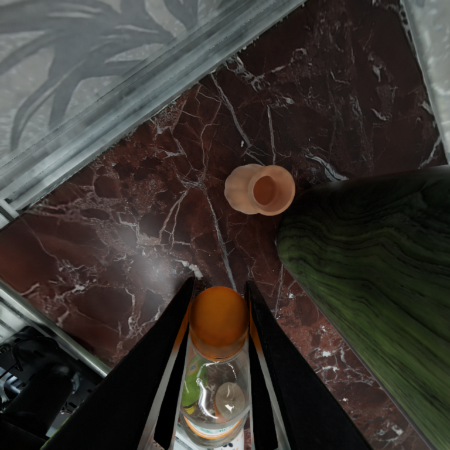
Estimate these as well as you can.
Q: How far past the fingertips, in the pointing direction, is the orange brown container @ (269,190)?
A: Projected onto the approach axis, the distance from the fingertips to the orange brown container @ (269,190) comes to 5.8 inches.
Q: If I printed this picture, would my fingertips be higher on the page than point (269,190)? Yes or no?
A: No.
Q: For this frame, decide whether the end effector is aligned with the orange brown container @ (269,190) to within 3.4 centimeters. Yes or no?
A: No
